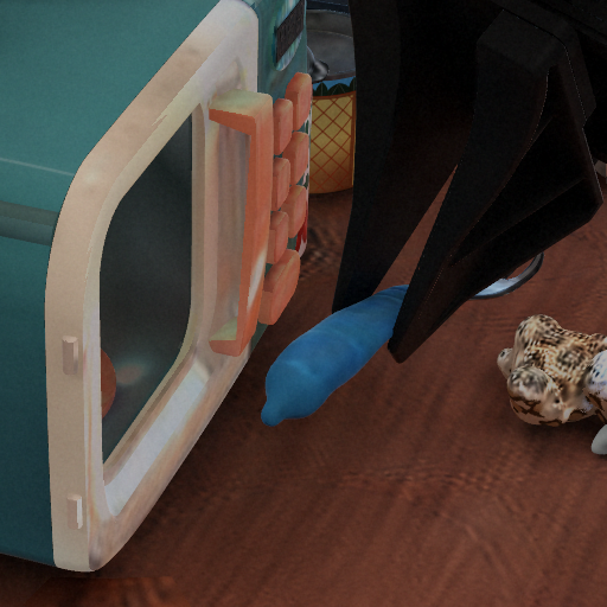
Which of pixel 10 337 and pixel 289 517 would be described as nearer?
pixel 10 337

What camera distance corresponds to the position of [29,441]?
2.134 ft

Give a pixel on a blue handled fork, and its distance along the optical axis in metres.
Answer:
(346, 352), 0.650 metres

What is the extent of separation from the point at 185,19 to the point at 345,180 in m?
0.235

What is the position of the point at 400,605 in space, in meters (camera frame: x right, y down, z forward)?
(0.031, 0.097, 0.707)

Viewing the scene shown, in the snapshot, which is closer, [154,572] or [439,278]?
[439,278]

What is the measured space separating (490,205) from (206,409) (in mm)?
165

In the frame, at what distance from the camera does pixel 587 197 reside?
2.215 ft

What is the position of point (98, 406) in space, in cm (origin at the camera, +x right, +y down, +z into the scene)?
(-6.0, 3.0, 65.0)

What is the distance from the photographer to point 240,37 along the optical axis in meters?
0.715

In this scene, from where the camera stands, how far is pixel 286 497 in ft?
2.472

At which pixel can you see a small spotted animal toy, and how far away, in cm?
(556, 374), 78.2 cm

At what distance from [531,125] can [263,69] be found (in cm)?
16.1

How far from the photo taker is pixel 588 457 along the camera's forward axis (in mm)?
780

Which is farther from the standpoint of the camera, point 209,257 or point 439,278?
point 209,257

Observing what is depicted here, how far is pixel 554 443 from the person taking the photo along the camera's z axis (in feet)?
2.580

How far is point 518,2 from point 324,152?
1.086 ft

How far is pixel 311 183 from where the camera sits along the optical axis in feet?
3.055

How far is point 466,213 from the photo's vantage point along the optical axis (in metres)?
0.637
